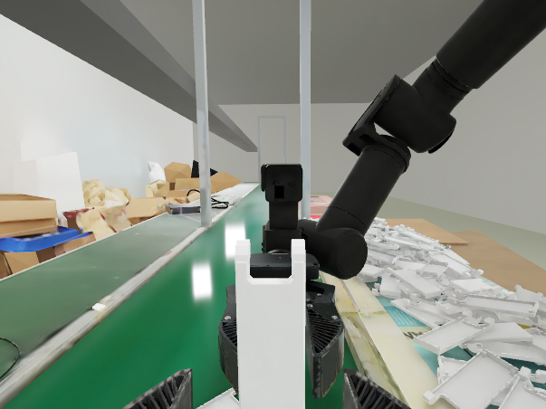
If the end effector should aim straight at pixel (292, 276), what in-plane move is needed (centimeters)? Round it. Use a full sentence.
The end effector points straight at pixel (292, 276) after shifting 1 cm right and 3 cm up.
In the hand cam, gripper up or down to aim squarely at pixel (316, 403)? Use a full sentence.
To face pixel (316, 403) head-on, the arm should shift in its camera frame down.
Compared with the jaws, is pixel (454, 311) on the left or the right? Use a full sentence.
The lateral correction needed for pixel (454, 311) is to the right.
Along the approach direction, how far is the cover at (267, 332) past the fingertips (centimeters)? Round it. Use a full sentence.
The axial distance from the jaws to the cover at (267, 332) is 4 cm.
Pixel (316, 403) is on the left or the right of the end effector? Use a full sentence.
In this image, pixel (316, 403) sits on the gripper's right.
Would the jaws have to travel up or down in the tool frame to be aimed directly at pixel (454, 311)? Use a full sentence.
For pointing at pixel (454, 311), the required vertical shift in gripper coordinates is down.
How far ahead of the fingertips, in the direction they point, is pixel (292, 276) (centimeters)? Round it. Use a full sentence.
The approach-axis offset between the TCP and pixel (292, 276) is 4 cm.
